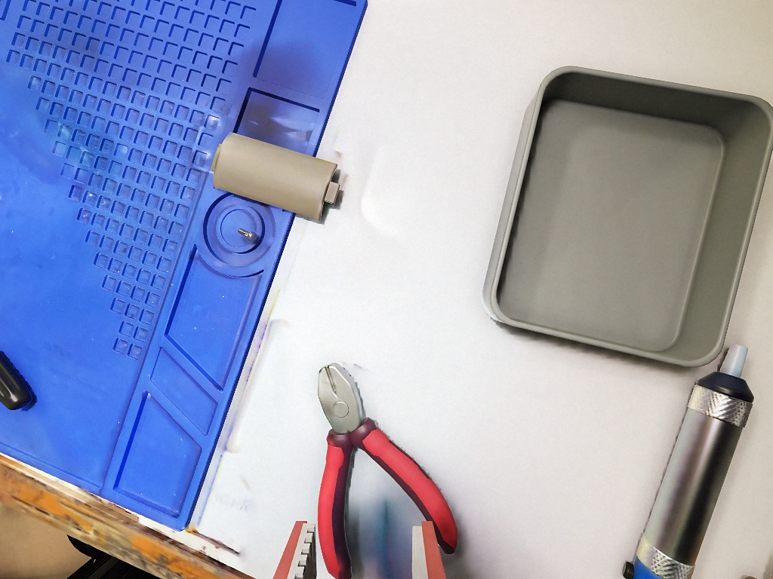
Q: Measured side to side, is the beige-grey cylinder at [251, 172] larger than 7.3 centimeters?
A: No
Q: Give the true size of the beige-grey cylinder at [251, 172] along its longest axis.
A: Approx. 6.6 centimeters
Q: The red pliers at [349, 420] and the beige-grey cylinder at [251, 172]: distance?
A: Approx. 13.2 centimeters
